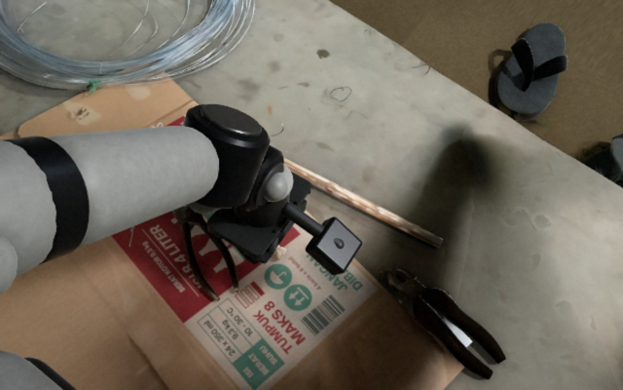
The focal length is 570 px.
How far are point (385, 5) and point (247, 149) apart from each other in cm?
89.5

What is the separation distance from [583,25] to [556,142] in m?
0.34

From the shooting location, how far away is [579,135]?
1.04 m

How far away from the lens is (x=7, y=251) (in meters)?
0.23

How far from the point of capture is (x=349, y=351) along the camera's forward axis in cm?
61.9

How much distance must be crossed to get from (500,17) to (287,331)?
0.88 meters

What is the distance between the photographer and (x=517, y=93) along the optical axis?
41.62 inches

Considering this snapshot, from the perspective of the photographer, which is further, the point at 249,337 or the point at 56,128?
the point at 56,128

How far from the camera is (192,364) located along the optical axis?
600 millimetres

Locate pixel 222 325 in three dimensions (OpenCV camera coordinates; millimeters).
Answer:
(-97, 141, 625)

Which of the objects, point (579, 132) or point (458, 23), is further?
point (458, 23)

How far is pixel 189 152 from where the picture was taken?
362 mm

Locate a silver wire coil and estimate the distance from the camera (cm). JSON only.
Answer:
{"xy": [22, 51], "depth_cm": 80.1}

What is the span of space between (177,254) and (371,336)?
0.787ft

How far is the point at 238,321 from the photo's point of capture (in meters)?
0.63

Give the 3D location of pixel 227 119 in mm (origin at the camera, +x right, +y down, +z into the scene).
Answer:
(-60, -54, 411)

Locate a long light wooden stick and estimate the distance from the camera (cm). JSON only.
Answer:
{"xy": [370, 207], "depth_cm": 71.3}

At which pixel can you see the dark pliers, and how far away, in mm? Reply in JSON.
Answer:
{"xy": [185, 212], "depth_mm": 684}

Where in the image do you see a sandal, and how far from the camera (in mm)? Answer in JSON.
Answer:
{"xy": [535, 54], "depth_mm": 1116}

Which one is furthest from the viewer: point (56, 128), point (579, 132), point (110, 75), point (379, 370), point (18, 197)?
point (579, 132)

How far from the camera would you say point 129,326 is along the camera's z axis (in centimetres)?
61.7
